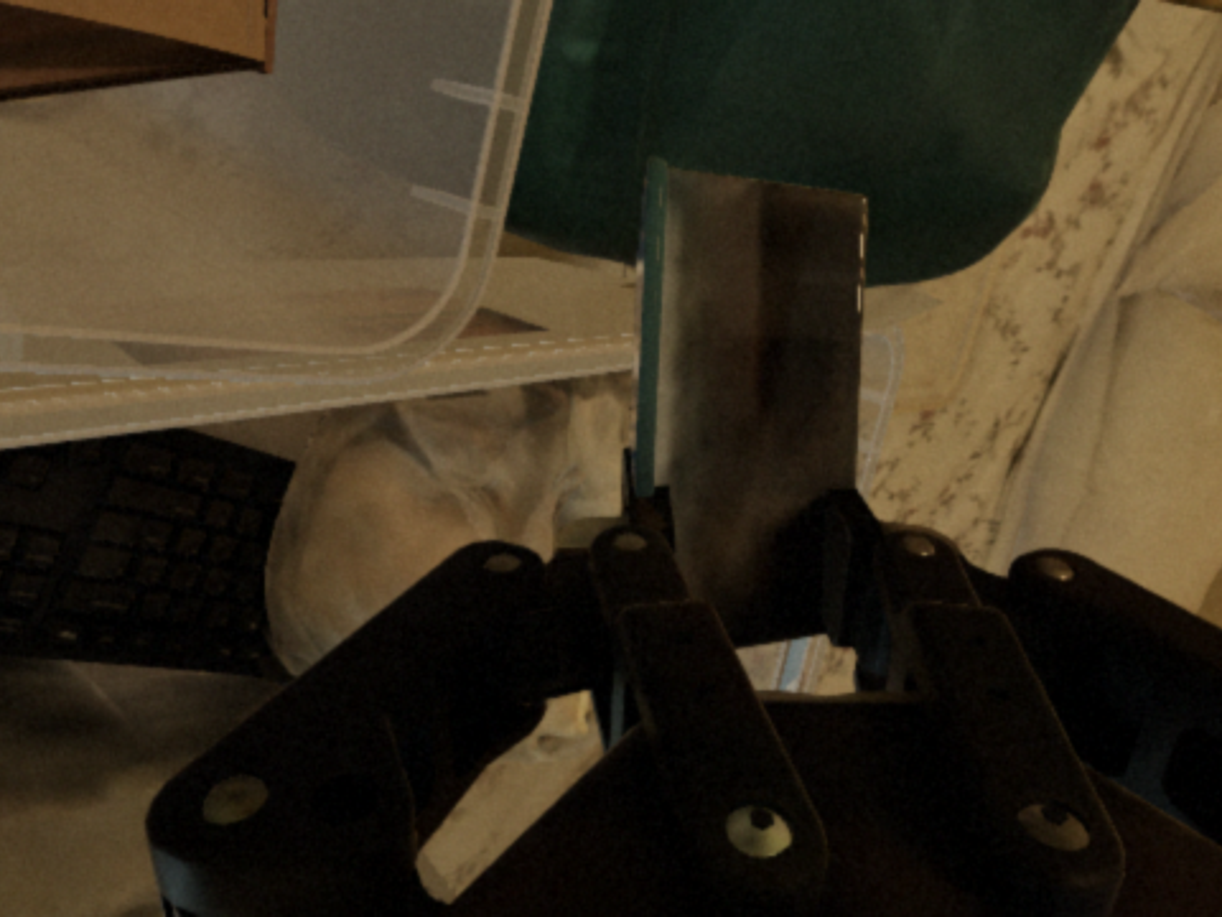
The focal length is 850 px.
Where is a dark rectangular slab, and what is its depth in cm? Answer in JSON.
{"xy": [772, 250], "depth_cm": 14.4}
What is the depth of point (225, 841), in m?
0.073
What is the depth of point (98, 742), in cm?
38.1
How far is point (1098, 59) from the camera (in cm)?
21.3
